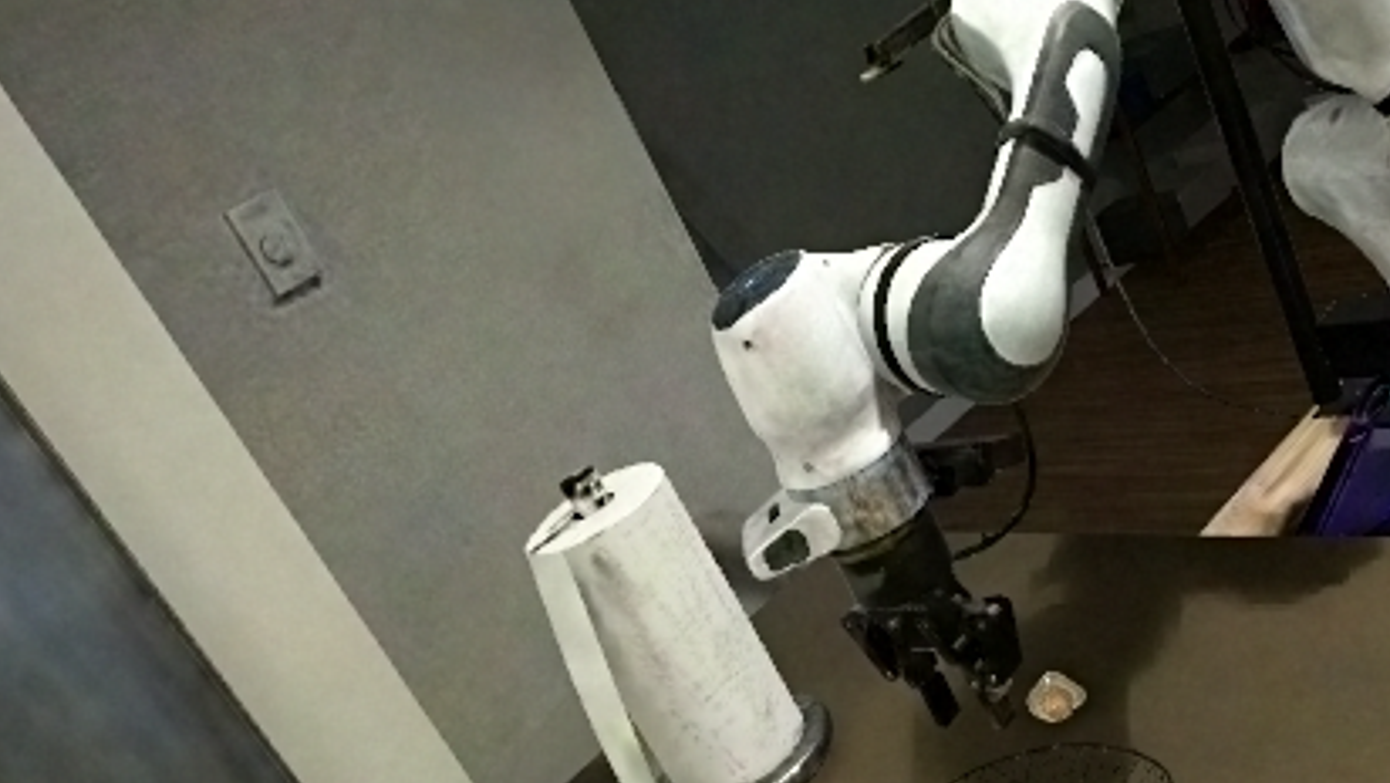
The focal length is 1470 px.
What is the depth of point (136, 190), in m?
1.803
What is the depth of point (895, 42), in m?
1.534
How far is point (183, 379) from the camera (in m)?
1.191
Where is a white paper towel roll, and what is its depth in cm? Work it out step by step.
Location: (676, 632)
Opposite edges: (577, 691), (738, 602)
Apparent size = sqrt((738 - 577)^2 + (691 - 602)^2) = 184 px
Actual size: about 16.3 cm
Distance = focal length * actual size / apparent size = 1470 * 16.3 / 184 = 130.2 cm
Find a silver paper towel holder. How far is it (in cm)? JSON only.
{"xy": [808, 761], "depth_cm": 132.7}
